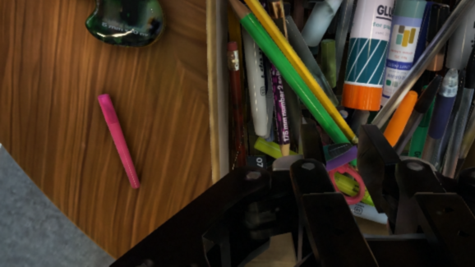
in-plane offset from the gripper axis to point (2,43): 23.8 centimetres to the left and 1.9 centimetres up.
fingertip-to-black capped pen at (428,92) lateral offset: 7.3 centimetres to the right.
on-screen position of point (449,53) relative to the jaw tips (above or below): Above.
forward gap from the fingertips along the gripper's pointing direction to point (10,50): 13.7 centimetres.
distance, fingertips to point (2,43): 27.5 centimetres.
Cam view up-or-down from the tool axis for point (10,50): Up.
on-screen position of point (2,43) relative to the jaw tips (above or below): Above.
